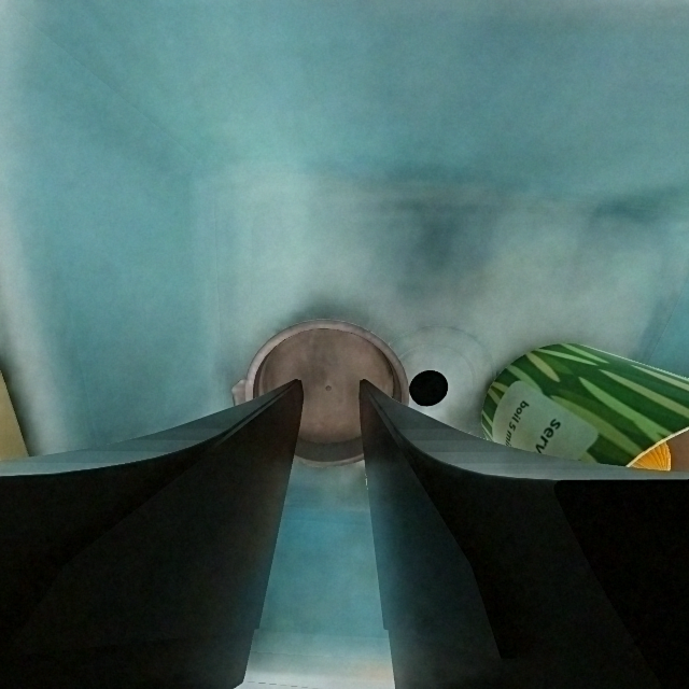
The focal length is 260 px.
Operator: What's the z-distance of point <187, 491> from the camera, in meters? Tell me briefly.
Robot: 0.034 metres.
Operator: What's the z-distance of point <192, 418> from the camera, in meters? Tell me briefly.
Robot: 0.100 metres.
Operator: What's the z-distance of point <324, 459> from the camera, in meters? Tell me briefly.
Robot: 0.113 metres.
